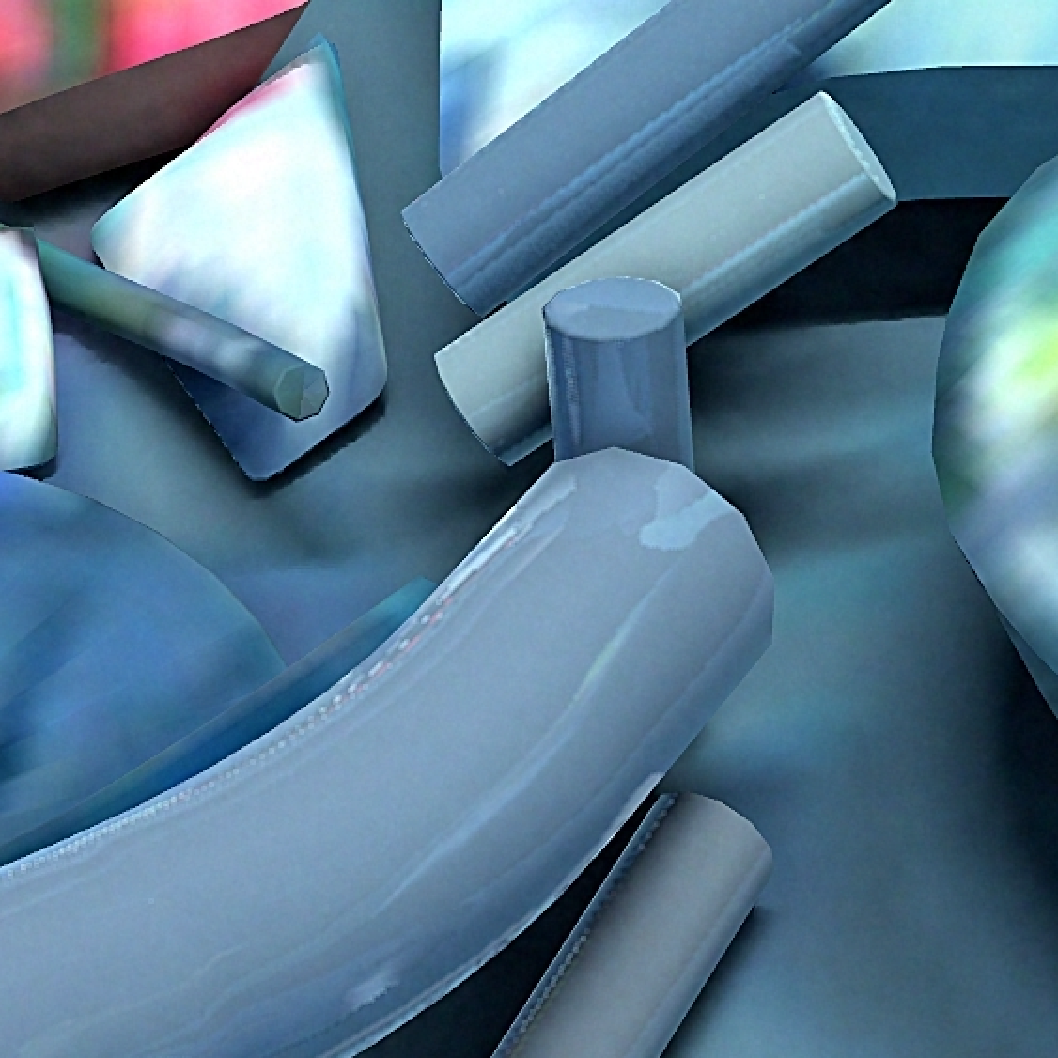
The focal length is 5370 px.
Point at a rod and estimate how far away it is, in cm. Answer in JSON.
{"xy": [470, 209], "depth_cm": 46.0}
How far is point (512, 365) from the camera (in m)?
0.46
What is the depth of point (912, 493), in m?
0.49
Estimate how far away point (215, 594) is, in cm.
48.3
